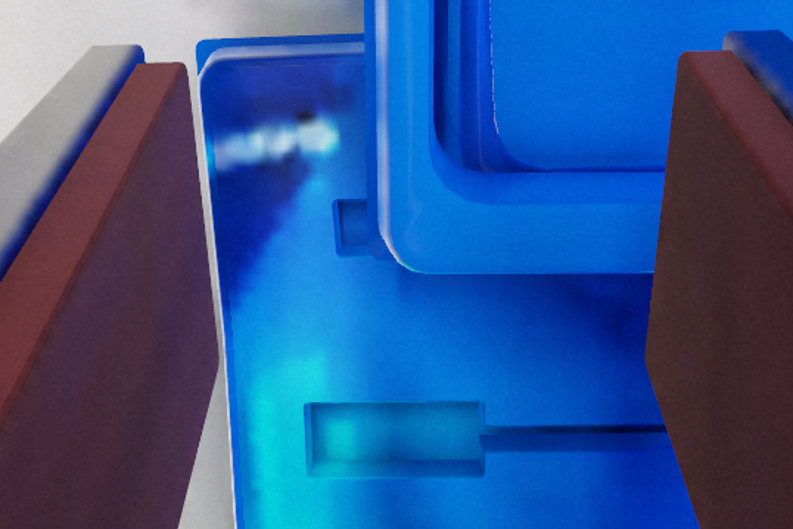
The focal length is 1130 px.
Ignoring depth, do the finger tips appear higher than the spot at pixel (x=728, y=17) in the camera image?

no

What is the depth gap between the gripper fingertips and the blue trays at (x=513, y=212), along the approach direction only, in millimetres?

approx. 53 mm

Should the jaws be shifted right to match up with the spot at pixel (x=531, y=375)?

yes

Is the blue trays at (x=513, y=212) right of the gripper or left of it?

right

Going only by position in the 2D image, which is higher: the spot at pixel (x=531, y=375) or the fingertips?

the fingertips

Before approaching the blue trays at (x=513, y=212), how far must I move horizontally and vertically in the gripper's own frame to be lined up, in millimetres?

right: 12 mm, down: 25 mm

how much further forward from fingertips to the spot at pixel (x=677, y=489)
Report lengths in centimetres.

approx. 8.6 cm

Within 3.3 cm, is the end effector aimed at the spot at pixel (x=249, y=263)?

no

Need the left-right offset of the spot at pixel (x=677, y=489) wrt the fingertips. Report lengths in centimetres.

right: 4.8 cm

